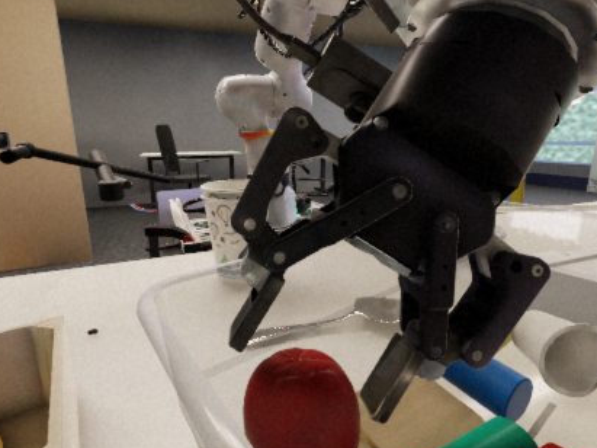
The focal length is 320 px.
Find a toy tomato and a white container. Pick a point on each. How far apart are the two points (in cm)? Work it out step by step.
Toy tomato: pixel (292, 419), depth ≈ 12.6 cm
White container: pixel (571, 374), depth ≈ 23.4 cm
Gap across the image ≈ 20.9 cm
Depth gap = 23.4 - 12.6 = 10.8 cm
Straight-line distance = √(gap across the image² + depth gap²) = √(20.9² + 10.8²) = 23.5 cm
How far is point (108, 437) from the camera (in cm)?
20.2
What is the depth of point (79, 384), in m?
0.245
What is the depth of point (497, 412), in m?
0.197
